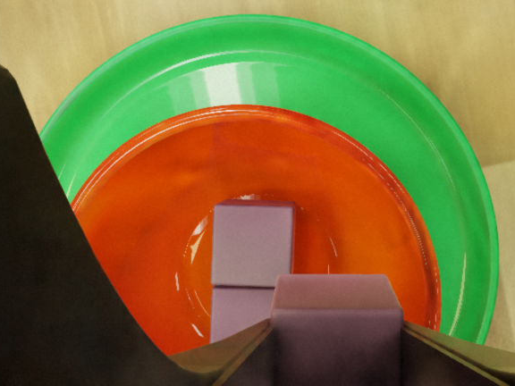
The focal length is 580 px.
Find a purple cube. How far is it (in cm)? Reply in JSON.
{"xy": [247, 236], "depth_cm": 18.3}
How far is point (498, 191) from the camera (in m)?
0.244
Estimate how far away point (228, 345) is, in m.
0.086
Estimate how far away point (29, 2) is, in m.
0.242
